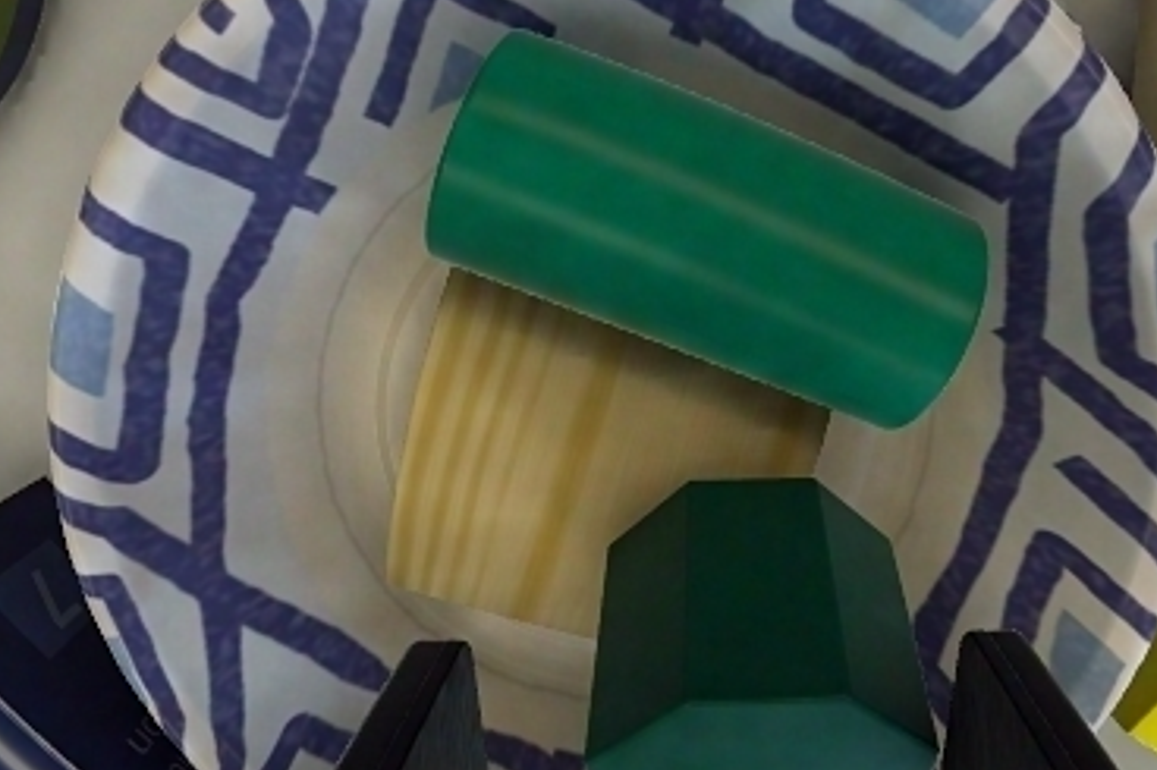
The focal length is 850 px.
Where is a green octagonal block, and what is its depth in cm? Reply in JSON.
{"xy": [721, 689], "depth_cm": 8.0}
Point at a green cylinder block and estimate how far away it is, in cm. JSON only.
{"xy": [812, 246], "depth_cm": 8.6}
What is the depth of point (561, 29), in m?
0.096
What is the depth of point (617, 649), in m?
0.095
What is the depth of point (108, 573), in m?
0.088
